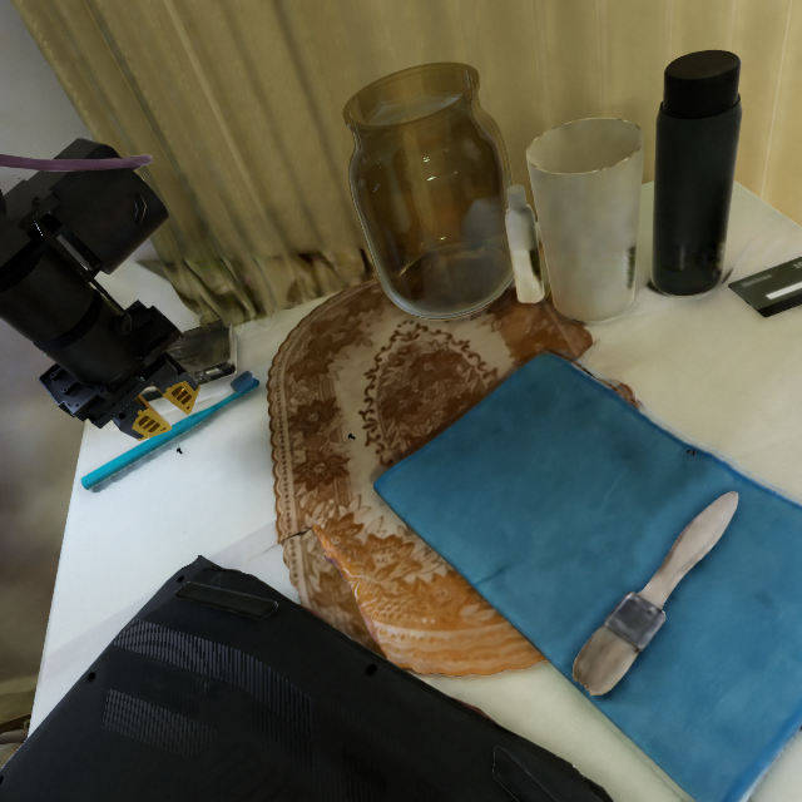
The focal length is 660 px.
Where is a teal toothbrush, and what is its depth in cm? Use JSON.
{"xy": [133, 456], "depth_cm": 60.1}
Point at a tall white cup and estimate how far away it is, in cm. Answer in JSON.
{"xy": [608, 172], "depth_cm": 47.6}
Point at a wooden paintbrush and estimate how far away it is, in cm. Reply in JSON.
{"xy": [645, 613], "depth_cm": 38.5}
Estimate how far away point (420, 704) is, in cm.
37.0
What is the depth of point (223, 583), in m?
0.461
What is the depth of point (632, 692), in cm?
36.6
